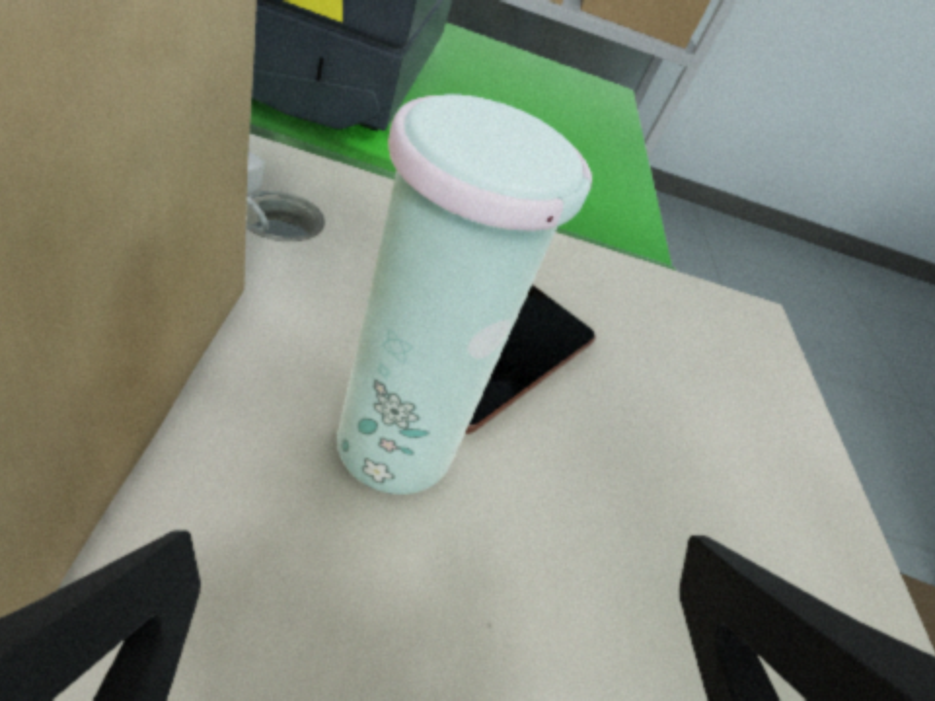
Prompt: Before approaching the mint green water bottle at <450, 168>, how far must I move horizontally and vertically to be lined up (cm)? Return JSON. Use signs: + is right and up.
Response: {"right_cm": 0.2, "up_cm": 5.6}

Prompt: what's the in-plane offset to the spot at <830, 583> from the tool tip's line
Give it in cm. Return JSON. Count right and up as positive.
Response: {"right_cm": 24.4, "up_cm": -20.4}

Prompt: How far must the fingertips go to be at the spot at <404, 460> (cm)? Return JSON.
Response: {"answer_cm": 20.7}

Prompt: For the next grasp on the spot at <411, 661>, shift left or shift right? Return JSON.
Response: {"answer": "left"}

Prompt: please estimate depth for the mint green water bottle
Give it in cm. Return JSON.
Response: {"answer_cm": 20.9}

